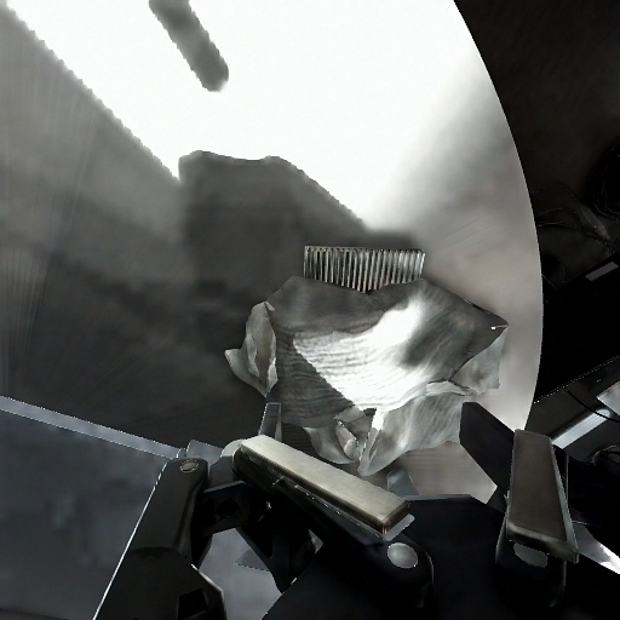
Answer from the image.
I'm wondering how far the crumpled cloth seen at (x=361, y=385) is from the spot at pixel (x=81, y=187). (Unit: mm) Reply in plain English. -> ~210 millimeters
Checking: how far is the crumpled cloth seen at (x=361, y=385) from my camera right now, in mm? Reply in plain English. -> Close to 195 millimeters.
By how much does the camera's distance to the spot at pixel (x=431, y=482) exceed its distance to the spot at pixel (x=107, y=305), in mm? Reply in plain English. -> The spot at pixel (x=431, y=482) is farther by 107 millimeters.
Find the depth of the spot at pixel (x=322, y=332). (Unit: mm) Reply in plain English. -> It's about 180 millimeters away.
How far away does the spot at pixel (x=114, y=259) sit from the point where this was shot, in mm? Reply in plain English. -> It's roughly 225 millimeters from the lens.
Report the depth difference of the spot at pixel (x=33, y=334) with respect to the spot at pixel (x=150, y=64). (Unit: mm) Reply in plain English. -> The gap is 77 millimeters.
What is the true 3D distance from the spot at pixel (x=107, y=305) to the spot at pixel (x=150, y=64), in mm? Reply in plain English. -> The distance is about 158 millimeters.
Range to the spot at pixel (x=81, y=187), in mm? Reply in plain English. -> About 203 millimeters.
